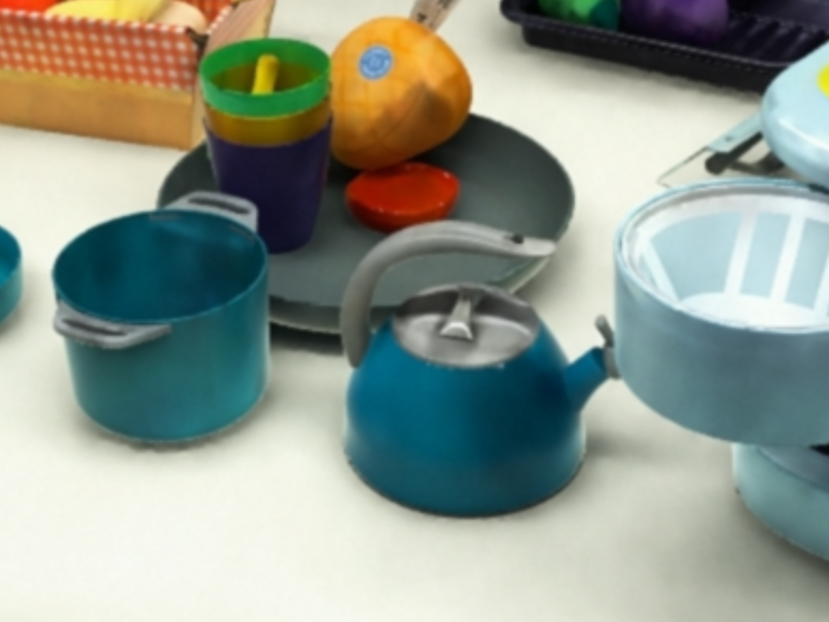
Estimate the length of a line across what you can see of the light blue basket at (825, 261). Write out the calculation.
Physical size ≈ 6.0 cm
Edges: (753, 183), (753, 327)
Apparent size = 327 - 183 = 144 px
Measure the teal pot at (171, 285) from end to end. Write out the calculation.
Physical size ≈ 11.4 cm
Edges: (53, 322), (268, 313)
Apparent size = √((268 - 53)² + (322 - 313)²) = 215 px
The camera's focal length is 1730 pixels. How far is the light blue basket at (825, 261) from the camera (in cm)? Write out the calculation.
Distance from the camera = focal length · physical size / apparent size = 1730 · 6.0 / 144 = 72.1 cm
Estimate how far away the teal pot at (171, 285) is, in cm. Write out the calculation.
Distance from the camera = focal length · physical size / apparent size = 1730 · 11.4 / 215 = 91.7 cm
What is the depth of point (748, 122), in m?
1.069
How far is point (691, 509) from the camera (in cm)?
83.4
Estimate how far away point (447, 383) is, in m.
0.824
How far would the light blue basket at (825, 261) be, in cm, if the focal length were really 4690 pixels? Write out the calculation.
Distance from the camera = focal length · physical size / apparent size = 4690 · 6.0 / 144 = 195.4 cm
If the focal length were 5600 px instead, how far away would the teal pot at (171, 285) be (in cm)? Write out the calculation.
Distance from the camera = focal length · physical size / apparent size = 5600 · 11.4 / 215 = 296.9 cm
